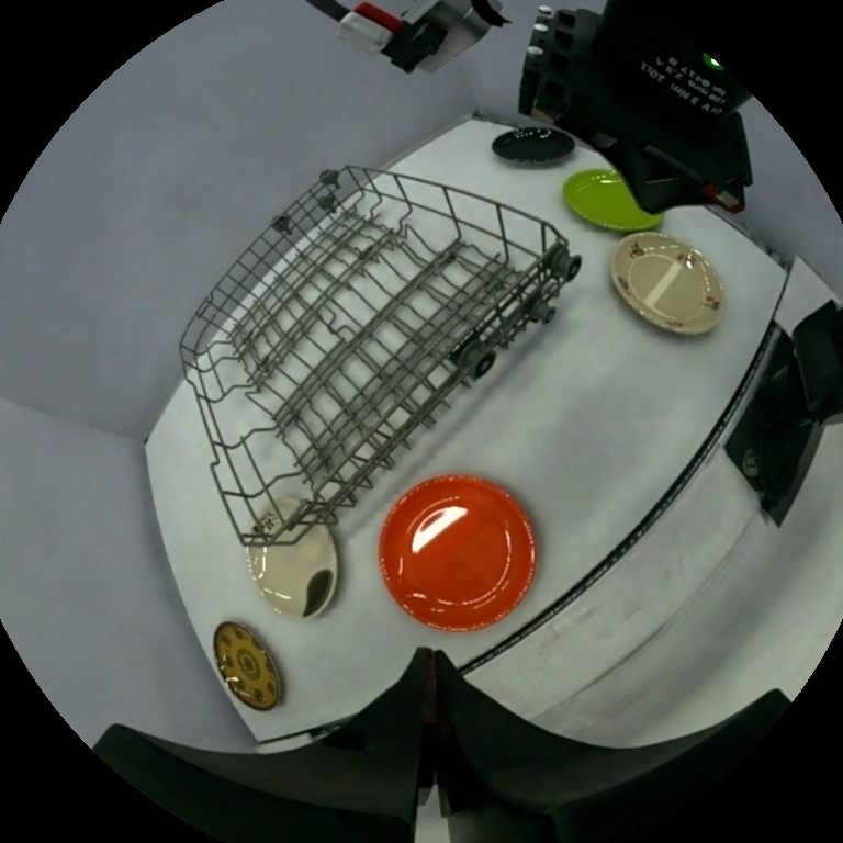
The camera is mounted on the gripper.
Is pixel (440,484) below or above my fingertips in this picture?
Above
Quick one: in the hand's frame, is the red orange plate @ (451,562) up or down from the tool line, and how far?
Down 0.110 meters
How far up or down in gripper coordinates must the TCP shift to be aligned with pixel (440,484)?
Down 0.042 meters
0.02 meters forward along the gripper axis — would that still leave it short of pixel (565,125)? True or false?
True
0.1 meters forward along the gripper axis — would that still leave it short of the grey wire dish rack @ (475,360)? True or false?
True
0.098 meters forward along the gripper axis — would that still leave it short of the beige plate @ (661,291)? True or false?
True
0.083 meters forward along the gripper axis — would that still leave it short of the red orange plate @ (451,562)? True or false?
True
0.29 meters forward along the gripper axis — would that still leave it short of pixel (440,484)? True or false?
False
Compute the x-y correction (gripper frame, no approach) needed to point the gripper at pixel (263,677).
Left 0.229 meters, down 0.342 meters
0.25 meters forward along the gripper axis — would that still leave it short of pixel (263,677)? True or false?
False
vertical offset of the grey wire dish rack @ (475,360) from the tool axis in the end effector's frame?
Up 0.078 meters
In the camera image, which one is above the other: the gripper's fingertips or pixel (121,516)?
Pixel (121,516)
